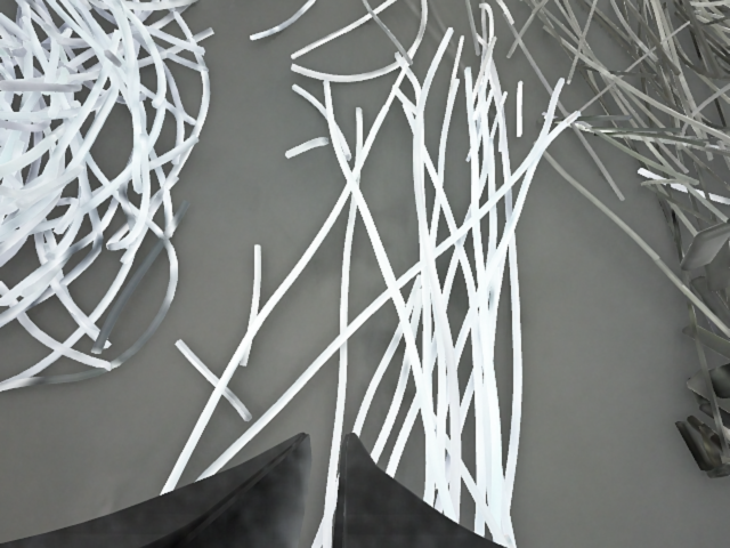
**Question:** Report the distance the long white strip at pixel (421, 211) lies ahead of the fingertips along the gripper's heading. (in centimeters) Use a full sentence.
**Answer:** Along the gripper's pointing direction, the long white strip at pixel (421, 211) lies ahead of the fingertips by 11.1 centimetres.

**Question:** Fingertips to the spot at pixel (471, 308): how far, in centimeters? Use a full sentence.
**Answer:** Right now, the spot at pixel (471, 308) is 11.4 centimetres from the gripper tips.

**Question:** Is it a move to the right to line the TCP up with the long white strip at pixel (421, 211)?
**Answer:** Yes

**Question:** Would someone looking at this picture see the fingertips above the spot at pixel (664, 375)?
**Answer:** No.

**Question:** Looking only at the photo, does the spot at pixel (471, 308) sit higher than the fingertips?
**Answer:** Yes.

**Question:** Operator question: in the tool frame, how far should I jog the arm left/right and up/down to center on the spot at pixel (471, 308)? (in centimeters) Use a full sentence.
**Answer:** The alignment correction needed for the spot at pixel (471, 308) in the tool frame is 6.6 centimetres to the right and 1.2 centimetres down.

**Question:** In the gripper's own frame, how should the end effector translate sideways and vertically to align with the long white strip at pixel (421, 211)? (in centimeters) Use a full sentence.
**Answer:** The alignment correction needed for the long white strip at pixel (421, 211) in gripper coordinates is 3.9 centimetres to the right and 3.4 centimetres up.

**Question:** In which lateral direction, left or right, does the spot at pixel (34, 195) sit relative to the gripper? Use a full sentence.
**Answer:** Relative to the end effector, the spot at pixel (34, 195) falls on the left.

